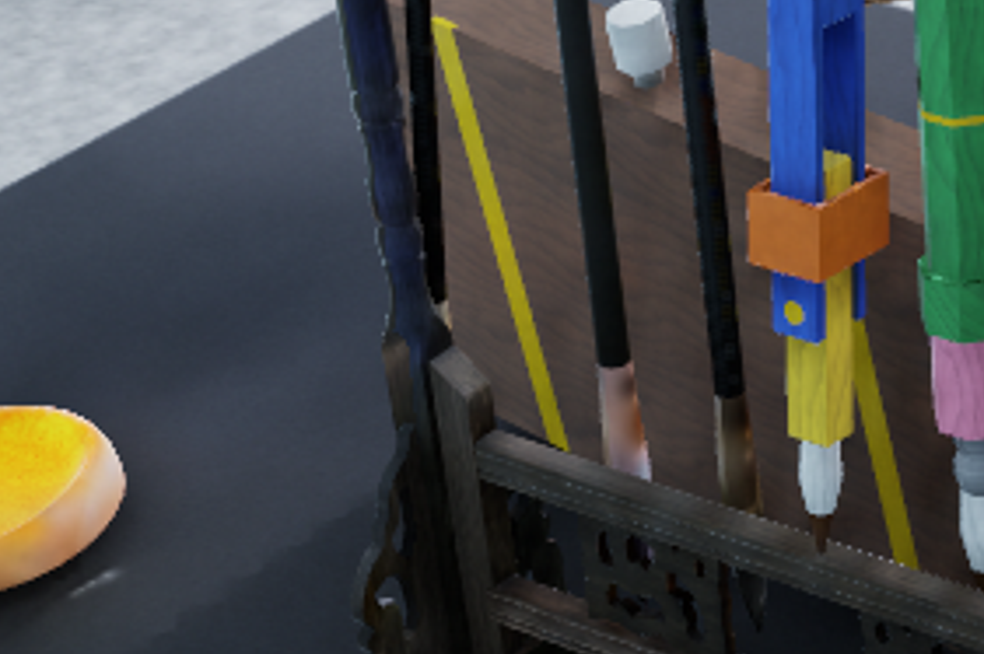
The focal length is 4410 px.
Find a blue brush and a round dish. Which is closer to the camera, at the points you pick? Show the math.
Blue brush: pixel (814, 103), depth ≈ 105.6 cm
Round dish: pixel (29, 477), depth ≈ 143.4 cm
Depths: 105.6 < 143.4
Closer: blue brush
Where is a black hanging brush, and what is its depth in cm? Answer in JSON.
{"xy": [621, 410], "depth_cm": 118.0}
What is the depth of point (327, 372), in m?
1.472
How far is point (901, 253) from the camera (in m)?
1.150
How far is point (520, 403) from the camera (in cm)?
138.1
